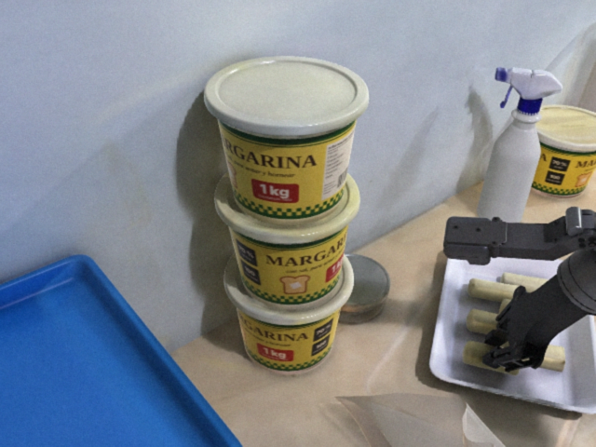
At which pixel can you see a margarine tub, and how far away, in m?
(271, 136), 0.451 m

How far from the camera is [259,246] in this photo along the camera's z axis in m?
0.53

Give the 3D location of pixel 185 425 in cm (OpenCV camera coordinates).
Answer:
(-7.8, 14.0, 40.2)

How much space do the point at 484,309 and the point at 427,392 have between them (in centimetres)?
15.6

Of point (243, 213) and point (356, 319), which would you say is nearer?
point (243, 213)

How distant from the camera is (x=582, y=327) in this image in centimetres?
68.8

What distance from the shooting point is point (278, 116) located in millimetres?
457

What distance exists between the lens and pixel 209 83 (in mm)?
498

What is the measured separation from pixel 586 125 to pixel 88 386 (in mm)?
831

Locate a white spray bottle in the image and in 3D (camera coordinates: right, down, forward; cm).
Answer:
(521, 156), at (31.0, -9.2, 80.2)

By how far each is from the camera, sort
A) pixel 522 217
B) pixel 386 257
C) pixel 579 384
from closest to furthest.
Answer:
1. pixel 579 384
2. pixel 386 257
3. pixel 522 217

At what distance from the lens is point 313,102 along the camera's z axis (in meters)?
0.48

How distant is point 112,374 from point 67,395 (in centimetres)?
3.3

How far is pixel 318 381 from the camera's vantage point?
647 mm

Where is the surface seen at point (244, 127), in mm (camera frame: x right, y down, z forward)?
(-41, -75, 448)

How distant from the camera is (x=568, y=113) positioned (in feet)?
3.12

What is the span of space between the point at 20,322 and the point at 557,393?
0.55 metres

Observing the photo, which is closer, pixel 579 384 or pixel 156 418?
pixel 156 418

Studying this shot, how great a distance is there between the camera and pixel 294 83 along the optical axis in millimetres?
507
